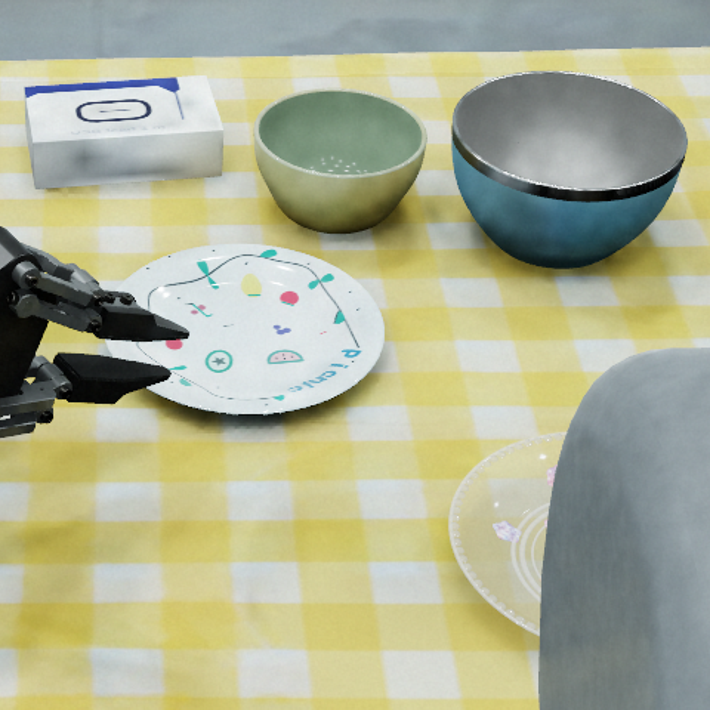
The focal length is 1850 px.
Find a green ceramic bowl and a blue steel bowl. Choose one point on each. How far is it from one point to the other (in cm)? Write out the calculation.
Green ceramic bowl: at (360, 156), depth ≈ 105.2 cm
Blue steel bowl: at (616, 151), depth ≈ 102.6 cm
Offset in the image plane ≈ 13.9 cm
Depth offset = 105.2 - 102.6 = 2.6 cm
Total distance = sqrt(offset in the image plane^2 + depth offset^2) = sqrt(13.9^2 + 2.6^2) = 14.1 cm
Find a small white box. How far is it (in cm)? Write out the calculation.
Pixel: (144, 127)
Edges: (26, 138), (221, 125)
Size in pixels = sqrt((221 - 26)^2 + (138 - 125)^2) = 195 px
Real size ≈ 11.1 cm
Depth = focal length * real size / size in pixels = 1850 * 11.1 / 195 = 105.3 cm
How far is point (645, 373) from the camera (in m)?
0.347
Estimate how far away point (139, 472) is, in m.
0.865
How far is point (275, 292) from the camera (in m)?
0.970
